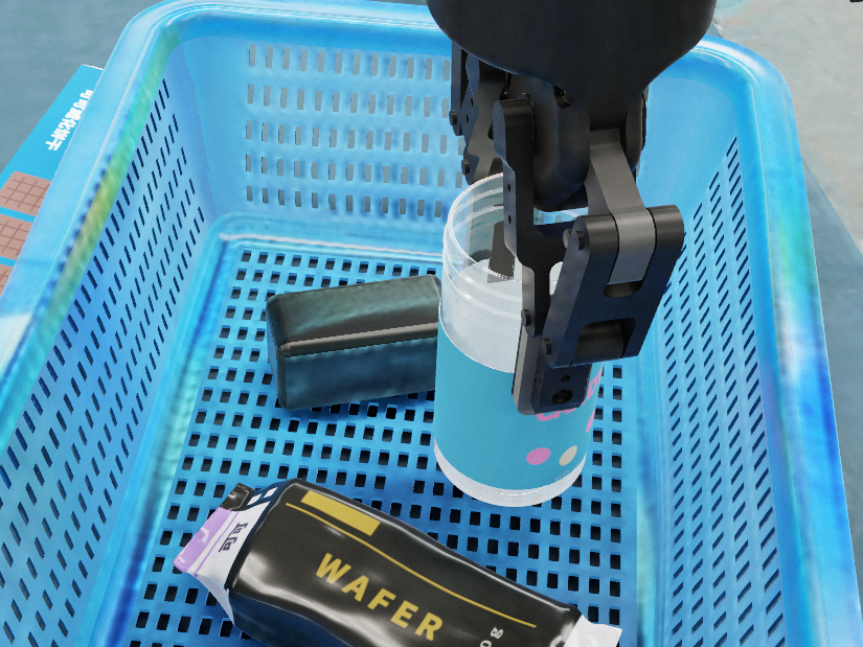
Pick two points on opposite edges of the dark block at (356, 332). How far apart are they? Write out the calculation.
Real span ≈ 4.6 cm
Edges: (350, 284), (365, 400)
Apparent span = √((365 - 350)² + (400 - 284)²) = 117 px
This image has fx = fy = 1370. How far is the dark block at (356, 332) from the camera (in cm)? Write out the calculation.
Depth = focal length · real span / apparent span = 1370 · 4.6 / 117 = 53.9 cm
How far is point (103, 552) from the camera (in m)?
0.480
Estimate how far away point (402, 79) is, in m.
0.568
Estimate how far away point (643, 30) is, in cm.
32.3
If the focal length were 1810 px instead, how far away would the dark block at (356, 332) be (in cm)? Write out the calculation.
Depth = focal length · real span / apparent span = 1810 · 4.6 / 117 = 71.2 cm
